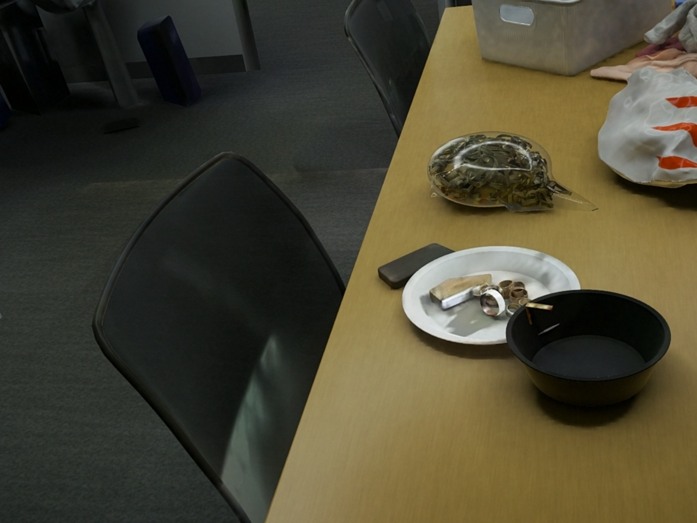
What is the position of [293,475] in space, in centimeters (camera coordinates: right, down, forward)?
(-5.9, 23.0, 95.4)

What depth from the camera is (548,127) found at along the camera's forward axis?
163.0cm

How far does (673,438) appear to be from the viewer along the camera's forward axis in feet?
3.009

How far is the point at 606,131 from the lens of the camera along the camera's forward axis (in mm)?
1444

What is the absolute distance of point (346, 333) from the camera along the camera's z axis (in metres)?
1.166

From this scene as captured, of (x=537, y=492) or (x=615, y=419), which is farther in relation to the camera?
(x=615, y=419)

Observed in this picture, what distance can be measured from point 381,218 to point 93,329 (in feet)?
1.898

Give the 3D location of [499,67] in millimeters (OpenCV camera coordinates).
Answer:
(328, -422, 1937)

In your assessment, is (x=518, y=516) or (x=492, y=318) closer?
(x=518, y=516)

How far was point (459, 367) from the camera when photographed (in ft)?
3.508

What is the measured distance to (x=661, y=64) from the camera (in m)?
1.751

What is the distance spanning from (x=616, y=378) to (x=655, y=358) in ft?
0.182

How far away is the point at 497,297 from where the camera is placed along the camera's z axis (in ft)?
3.693

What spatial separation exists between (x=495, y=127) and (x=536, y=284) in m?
0.550

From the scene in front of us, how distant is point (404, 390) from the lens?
1047 mm

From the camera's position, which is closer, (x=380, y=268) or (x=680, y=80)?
(x=380, y=268)

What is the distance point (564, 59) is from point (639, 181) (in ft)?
1.794
